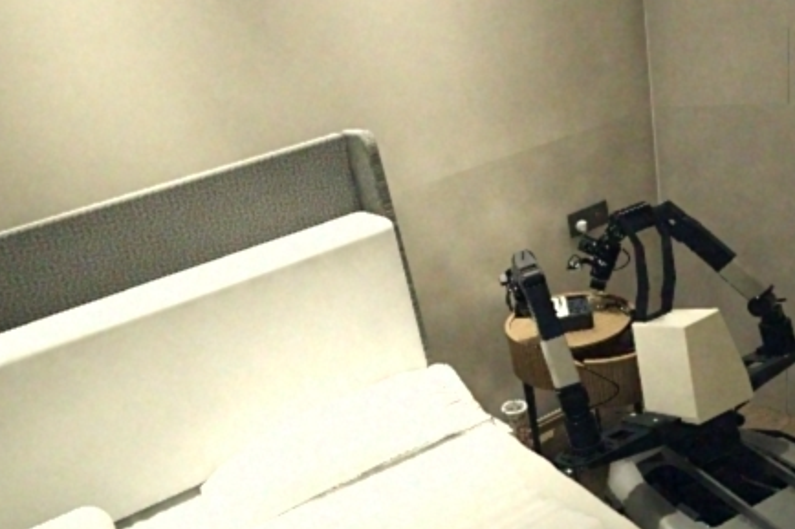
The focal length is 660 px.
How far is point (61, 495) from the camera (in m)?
1.574
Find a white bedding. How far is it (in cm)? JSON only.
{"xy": [416, 420], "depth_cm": 166.0}
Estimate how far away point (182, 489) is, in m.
1.703
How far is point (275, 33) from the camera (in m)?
1.739
